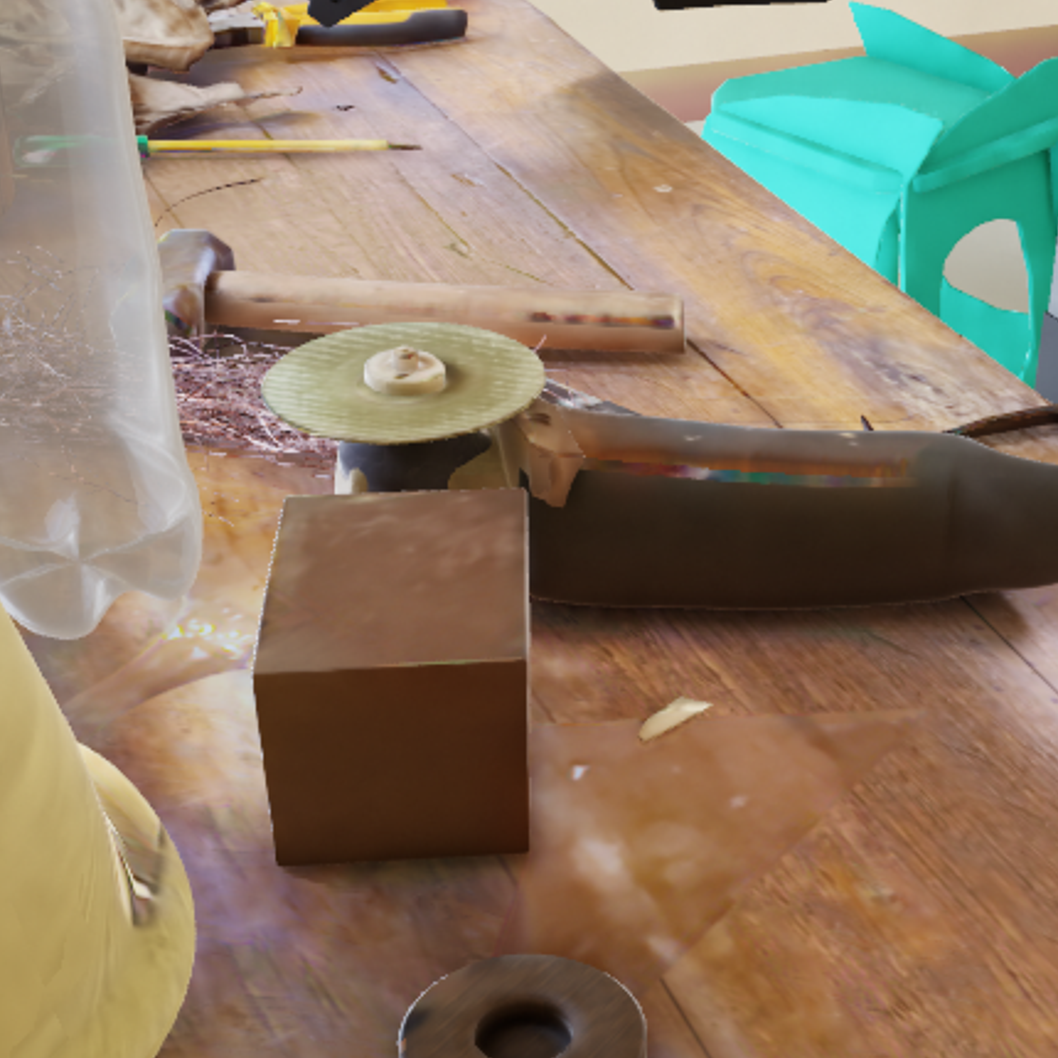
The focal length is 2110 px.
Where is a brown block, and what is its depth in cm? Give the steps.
Position in the image: (370, 680)
Edge pixels: (251, 681), (531, 673)
Size in pixels = sqrt((531 - 251)**2 + (681 - 673)**2) = 280 px
Physical size ~ 8.6 cm
Distance from the camera = focal length * physical size / size in pixels = 2110 * 8.6 / 280 = 64.8 cm
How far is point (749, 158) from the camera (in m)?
2.306
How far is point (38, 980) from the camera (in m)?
0.565
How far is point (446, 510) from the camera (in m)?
0.736
